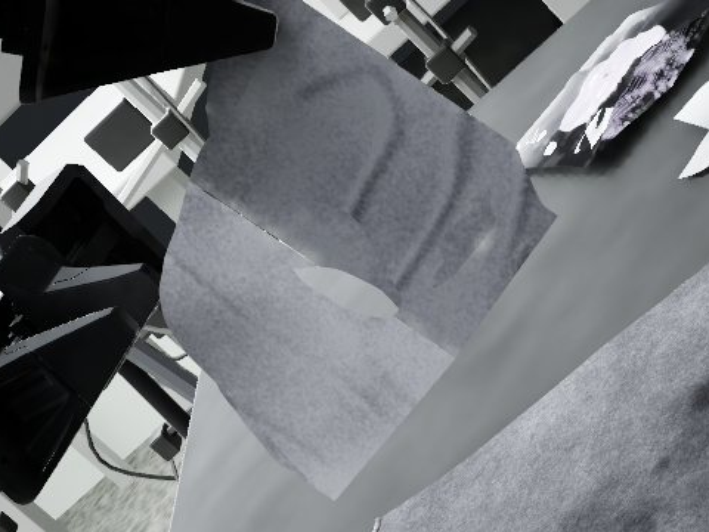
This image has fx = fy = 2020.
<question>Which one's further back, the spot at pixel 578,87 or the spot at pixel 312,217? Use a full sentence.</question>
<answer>Between the spot at pixel 578,87 and the spot at pixel 312,217, the object deeper in the scene is the spot at pixel 578,87.</answer>
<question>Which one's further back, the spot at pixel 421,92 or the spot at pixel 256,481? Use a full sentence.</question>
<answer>Between the spot at pixel 421,92 and the spot at pixel 256,481, the object deeper in the scene is the spot at pixel 256,481.</answer>
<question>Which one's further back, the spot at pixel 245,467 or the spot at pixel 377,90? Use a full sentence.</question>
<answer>Between the spot at pixel 245,467 and the spot at pixel 377,90, the object deeper in the scene is the spot at pixel 245,467.</answer>
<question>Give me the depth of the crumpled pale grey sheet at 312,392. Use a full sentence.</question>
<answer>The crumpled pale grey sheet at 312,392 has a depth from the camera of 67.4 cm.</answer>
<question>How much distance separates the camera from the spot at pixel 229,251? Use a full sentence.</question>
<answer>As far as I can tell, the spot at pixel 229,251 is 65.0 cm from the camera.</answer>
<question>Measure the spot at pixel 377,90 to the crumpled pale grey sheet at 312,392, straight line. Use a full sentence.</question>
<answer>The distance separating the spot at pixel 377,90 and the crumpled pale grey sheet at 312,392 is roughly 10.9 cm.</answer>
